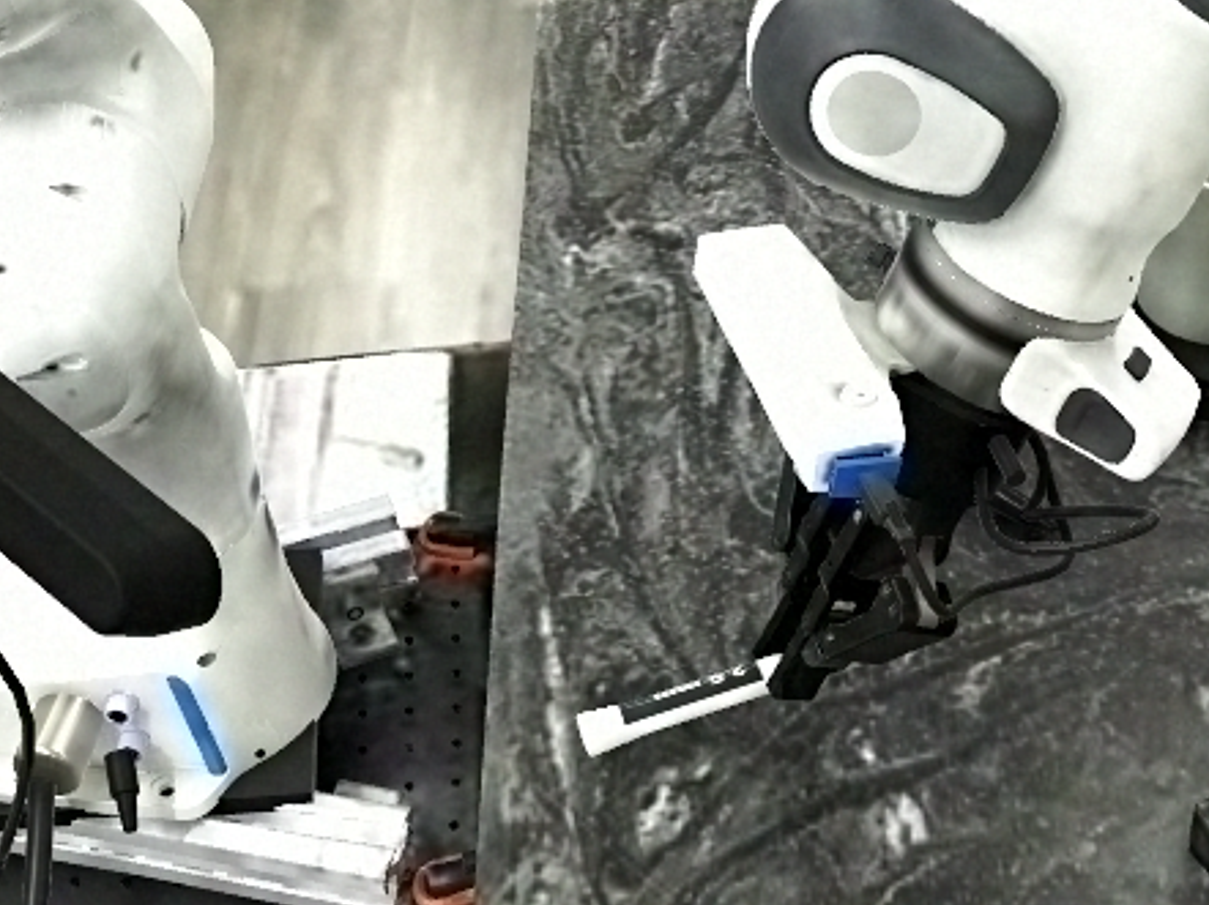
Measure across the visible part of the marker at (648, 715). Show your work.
Physical size ≈ 8.3 cm
Endpoints: (582, 736), (768, 679)
Size in pixels = sqrt((768 - 582)^2 + (736 - 679)^2) = 195 px
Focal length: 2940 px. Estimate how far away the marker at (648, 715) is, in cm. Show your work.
Distance from the camera = focal length * physical size / size in pixels = 2940 * 8.3 / 195 = 125.1 cm
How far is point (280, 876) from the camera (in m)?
1.51
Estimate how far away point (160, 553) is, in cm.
80.0
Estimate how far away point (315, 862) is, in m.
1.48
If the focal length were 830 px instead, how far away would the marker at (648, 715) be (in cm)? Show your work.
Distance from the camera = focal length * physical size / size in pixels = 830 * 8.3 / 195 = 35.3 cm
